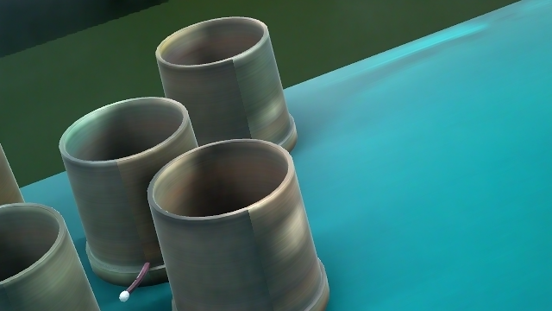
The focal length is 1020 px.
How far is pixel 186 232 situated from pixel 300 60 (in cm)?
207.1

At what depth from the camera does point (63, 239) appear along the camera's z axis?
374 mm

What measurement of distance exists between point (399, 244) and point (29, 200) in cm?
20.4

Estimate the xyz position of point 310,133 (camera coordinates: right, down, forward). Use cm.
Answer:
(1.8, -1.1, 53.2)

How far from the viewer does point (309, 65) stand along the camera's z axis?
238.9 cm

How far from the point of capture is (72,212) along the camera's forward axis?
1.672 feet

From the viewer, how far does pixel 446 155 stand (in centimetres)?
48.8

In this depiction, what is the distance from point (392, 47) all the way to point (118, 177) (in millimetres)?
2014

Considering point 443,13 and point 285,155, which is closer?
point 285,155

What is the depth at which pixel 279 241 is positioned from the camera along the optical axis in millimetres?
377

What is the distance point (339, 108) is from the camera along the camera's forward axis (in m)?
0.550

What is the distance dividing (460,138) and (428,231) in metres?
0.077

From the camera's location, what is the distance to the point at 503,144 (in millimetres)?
486

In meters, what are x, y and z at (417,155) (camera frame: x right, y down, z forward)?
(0.069, 0.000, 0.493)

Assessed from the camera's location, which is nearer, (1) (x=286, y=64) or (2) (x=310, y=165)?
(2) (x=310, y=165)

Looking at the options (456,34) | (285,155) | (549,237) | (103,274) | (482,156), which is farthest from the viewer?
(456,34)

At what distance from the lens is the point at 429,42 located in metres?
0.600

